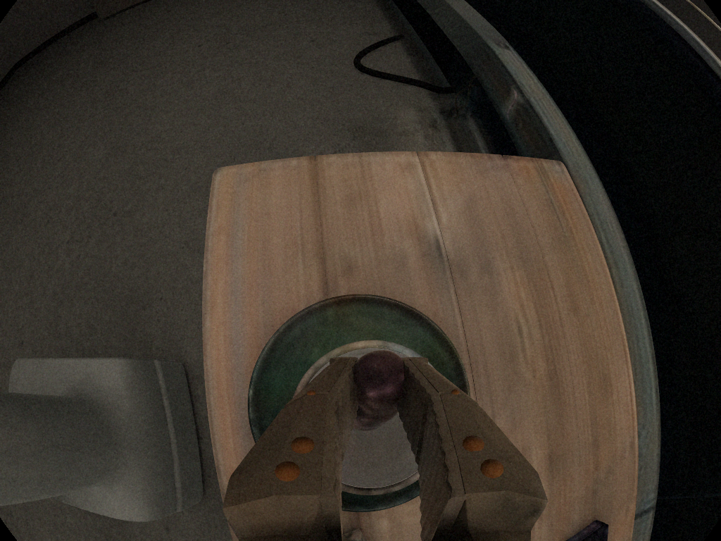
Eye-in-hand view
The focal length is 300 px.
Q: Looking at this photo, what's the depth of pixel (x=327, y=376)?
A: 117 mm.
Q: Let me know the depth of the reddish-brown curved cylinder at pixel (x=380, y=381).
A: 119 mm.
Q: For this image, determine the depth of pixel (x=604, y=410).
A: 299 mm.
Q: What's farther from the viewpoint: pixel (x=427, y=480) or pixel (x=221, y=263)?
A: Pixel (x=221, y=263).
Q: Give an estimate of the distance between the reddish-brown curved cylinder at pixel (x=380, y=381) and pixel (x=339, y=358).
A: 25 mm.
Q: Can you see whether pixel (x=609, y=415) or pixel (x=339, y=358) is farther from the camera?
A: Pixel (x=609, y=415).
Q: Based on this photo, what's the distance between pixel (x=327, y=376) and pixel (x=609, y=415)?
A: 450 mm.
